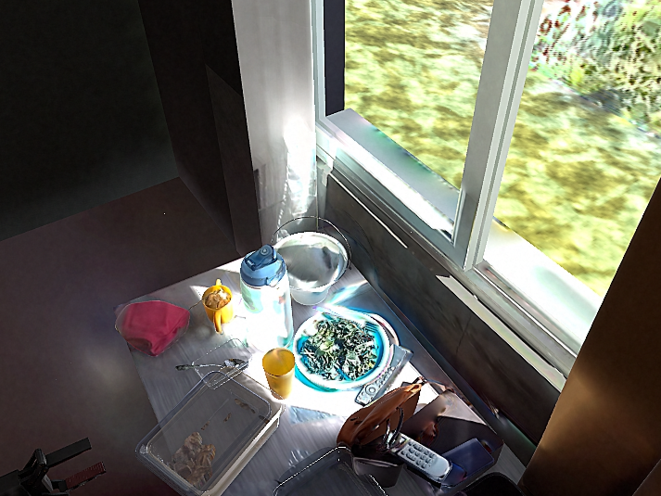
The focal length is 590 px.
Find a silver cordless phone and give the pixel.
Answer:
(429, 461)

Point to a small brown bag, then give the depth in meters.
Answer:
(389, 408), 1.179 meters

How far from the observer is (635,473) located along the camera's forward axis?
34.98 inches

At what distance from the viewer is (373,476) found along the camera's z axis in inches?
46.71

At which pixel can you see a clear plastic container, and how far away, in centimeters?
(226, 428), 121.8 centimeters

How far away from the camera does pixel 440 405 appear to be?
1252mm

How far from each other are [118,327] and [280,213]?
22.64 inches

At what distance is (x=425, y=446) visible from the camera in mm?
1183

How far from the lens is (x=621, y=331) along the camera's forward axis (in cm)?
78.3

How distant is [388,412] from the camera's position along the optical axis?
1.172 metres

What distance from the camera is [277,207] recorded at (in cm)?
177.4

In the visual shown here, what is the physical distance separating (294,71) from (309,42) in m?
0.103

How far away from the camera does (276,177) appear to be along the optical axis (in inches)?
66.83

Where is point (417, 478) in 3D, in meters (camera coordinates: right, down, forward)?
(0.178, 0.472, 1.204)

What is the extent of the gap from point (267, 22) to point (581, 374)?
102.2cm

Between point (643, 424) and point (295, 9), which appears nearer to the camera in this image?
point (643, 424)

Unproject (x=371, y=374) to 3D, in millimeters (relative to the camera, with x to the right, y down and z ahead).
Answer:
(96, 297, 1389)

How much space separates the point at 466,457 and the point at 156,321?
2.710 ft

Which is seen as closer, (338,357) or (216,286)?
(338,357)

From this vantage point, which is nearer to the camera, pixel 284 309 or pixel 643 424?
pixel 643 424
